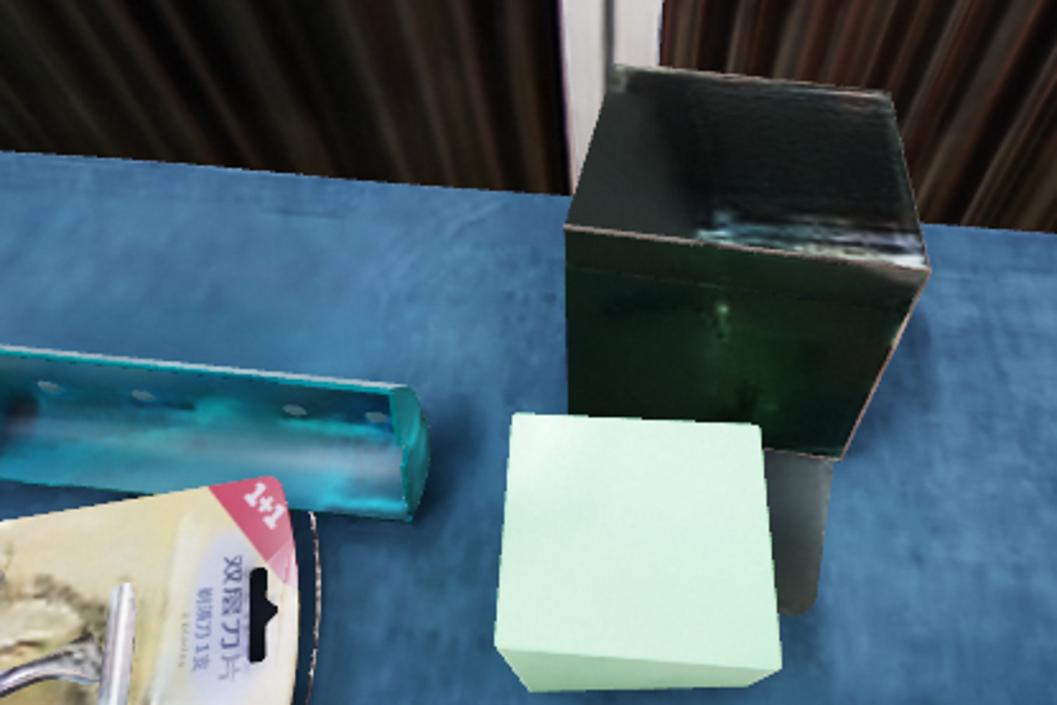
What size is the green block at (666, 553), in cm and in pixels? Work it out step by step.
Real size ≈ 6.7 cm
Opposite edges: (502, 553), (771, 553)
Size in pixels = 771 - 502 = 269 px
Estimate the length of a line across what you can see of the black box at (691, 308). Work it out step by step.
Real size ≈ 10.8 cm
Opposite edges: (565, 269), (885, 368)
Size in pixels = √((885 - 565)² + (368 - 269)²) = 335 px
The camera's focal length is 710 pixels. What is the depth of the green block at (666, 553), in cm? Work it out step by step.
Depth = focal length × real size / size in pixels = 710 × 6.7 / 269 = 17.7 cm
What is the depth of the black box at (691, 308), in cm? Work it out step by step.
Depth = focal length × real size / size in pixels = 710 × 10.8 / 335 = 22.9 cm
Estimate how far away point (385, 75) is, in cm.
39.1
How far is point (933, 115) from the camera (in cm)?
48.9
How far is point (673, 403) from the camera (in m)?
0.259
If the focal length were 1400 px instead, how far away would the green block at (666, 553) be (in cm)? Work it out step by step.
Depth = focal length × real size / size in pixels = 1400 × 6.7 / 269 = 34.9 cm
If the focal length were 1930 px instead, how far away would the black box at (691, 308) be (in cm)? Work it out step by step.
Depth = focal length × real size / size in pixels = 1930 × 10.8 / 335 = 62.2 cm
